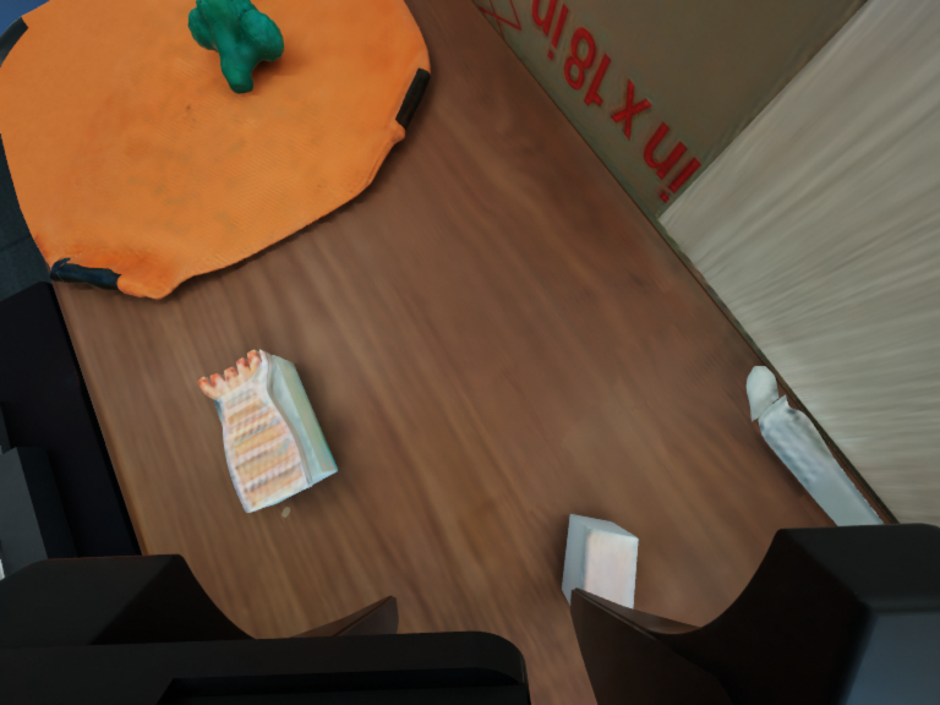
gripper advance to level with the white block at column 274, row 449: 5.4cm.
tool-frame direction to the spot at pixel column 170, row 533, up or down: Down.
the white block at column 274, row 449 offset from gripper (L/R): 9.7cm left.
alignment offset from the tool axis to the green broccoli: 15.6cm left, 24.7cm up.
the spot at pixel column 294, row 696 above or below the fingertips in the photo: Below.
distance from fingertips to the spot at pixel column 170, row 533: 17.4cm.
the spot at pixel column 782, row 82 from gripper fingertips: 22.6cm.
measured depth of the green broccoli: 23.7cm.
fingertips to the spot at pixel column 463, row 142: 25.4cm.
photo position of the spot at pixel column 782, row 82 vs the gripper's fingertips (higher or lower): Higher.
